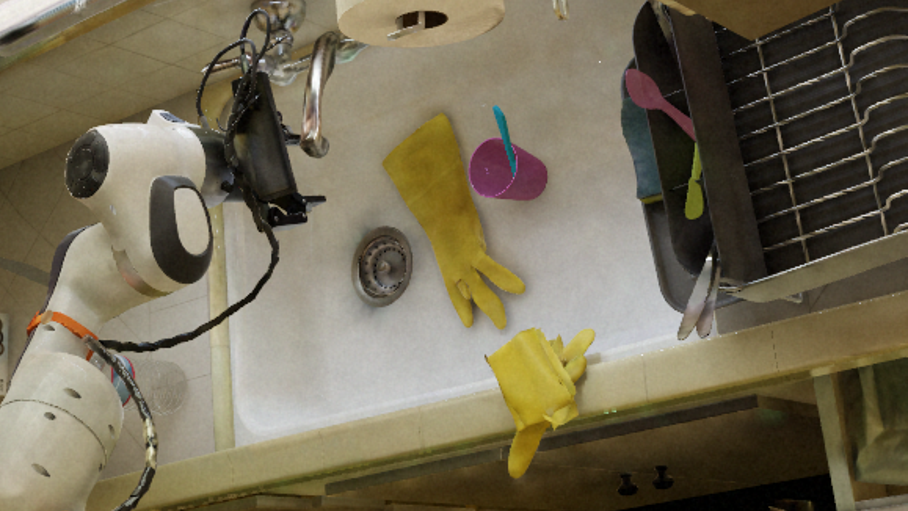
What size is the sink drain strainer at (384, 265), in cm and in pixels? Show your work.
Actual span ≈ 7.9 cm
Endpoints: (384, 238), (384, 295)
Span in pixels = 295 − 238 = 57 px
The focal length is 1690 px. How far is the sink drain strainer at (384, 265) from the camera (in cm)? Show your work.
Distance = focal length × actual span / span in pixels = 1690 × 7.9 / 57 = 234.2 cm
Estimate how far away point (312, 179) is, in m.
2.44
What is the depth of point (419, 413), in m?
1.99
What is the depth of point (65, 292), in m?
1.72
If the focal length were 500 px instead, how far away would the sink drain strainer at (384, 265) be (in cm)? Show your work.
Distance = focal length × actual span / span in pixels = 500 × 7.9 / 57 = 69.3 cm
